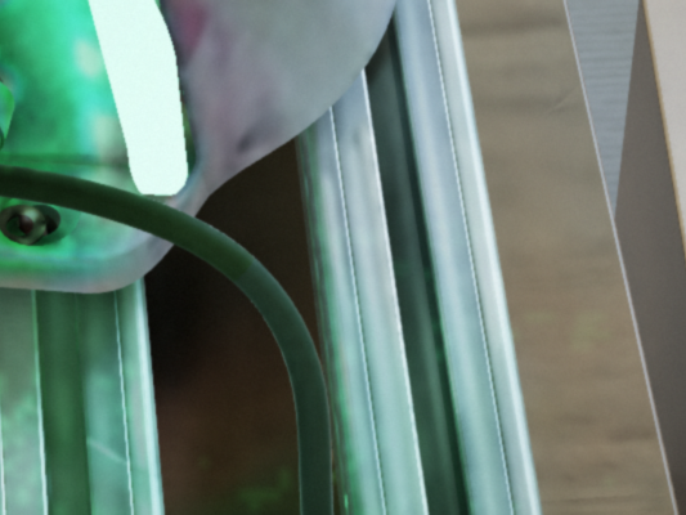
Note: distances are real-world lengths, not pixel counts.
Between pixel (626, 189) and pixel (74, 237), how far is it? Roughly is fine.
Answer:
55 cm
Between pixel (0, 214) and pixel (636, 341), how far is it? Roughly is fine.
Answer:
15 cm
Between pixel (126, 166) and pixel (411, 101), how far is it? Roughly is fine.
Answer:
8 cm
